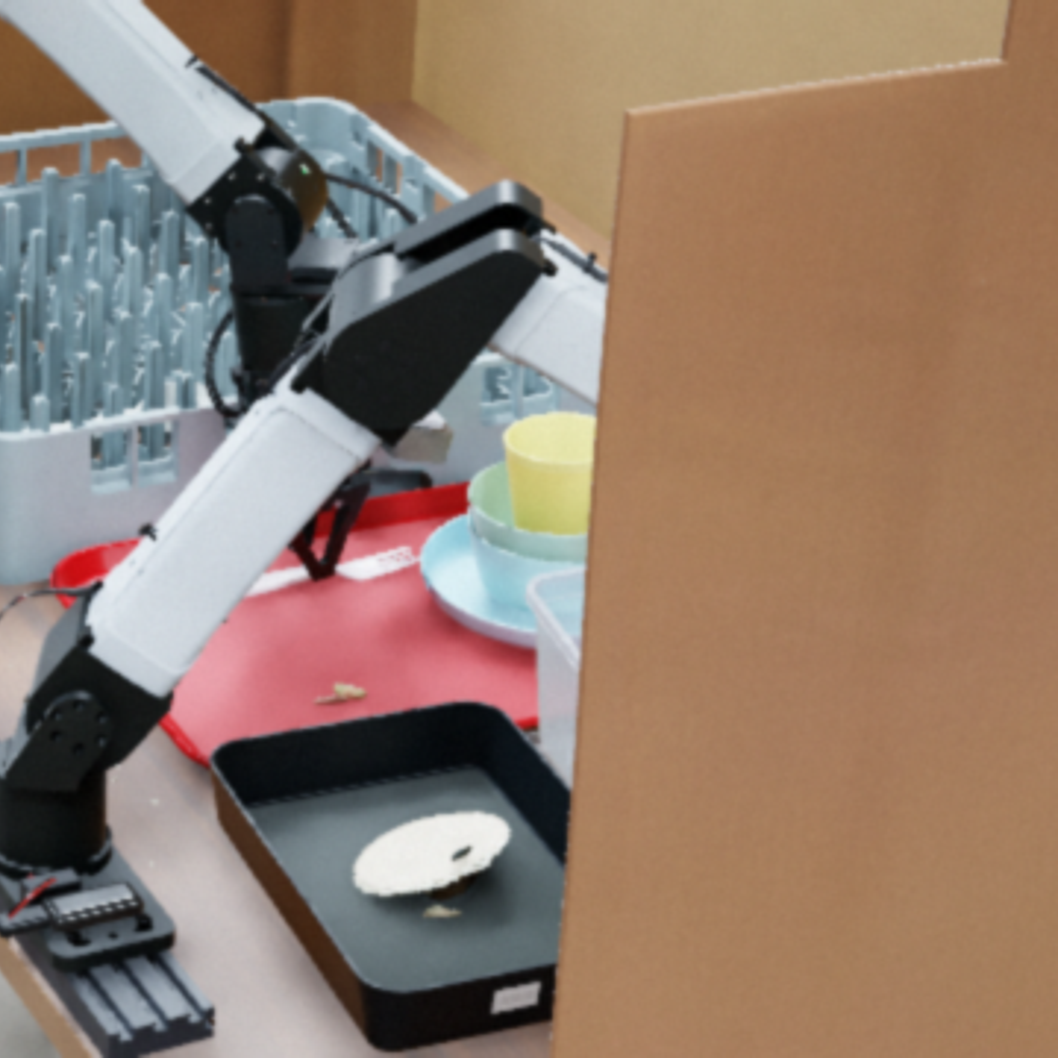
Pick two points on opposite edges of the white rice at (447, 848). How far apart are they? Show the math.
Real size ≈ 8.9 cm
Edges: (355, 872), (508, 833)
Size in pixels = √((508 - 355)² + (872 - 833)²) = 158 px
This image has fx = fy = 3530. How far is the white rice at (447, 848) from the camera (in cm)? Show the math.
Distance = focal length × real size / size in pixels = 3530 × 8.9 / 158 = 198.8 cm
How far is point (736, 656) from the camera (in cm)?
134.0
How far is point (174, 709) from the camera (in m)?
2.133
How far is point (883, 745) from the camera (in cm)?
139.9
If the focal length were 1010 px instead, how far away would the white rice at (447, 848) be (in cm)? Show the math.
Distance = focal length × real size / size in pixels = 1010 × 8.9 / 158 = 56.9 cm
